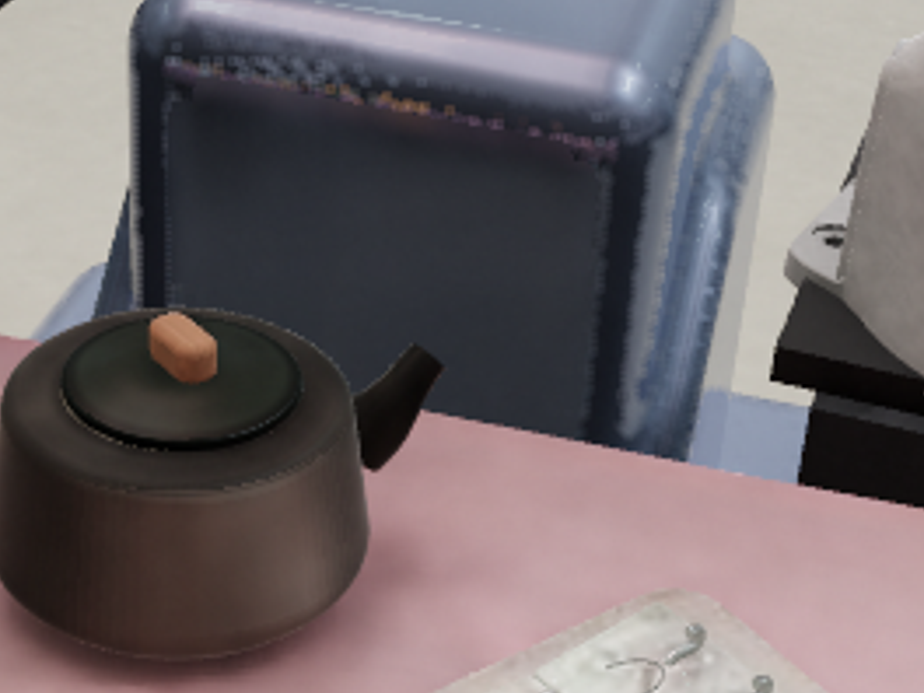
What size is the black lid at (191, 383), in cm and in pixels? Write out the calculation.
Physical size ≈ 6.0 cm
Endpoints: (59, 383), (303, 383)
Size in the image = 303 - 59 = 244 px
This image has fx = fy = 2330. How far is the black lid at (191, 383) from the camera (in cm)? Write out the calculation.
Distance from the camera = focal length × physical size / size in the image = 2330 × 6.0 / 244 = 57.3 cm
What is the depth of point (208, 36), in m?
0.841
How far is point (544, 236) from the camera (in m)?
0.858
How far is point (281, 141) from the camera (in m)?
0.854
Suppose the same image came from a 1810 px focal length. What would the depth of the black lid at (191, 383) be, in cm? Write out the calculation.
Distance from the camera = focal length × physical size / size in the image = 1810 × 6.0 / 244 = 44.5 cm
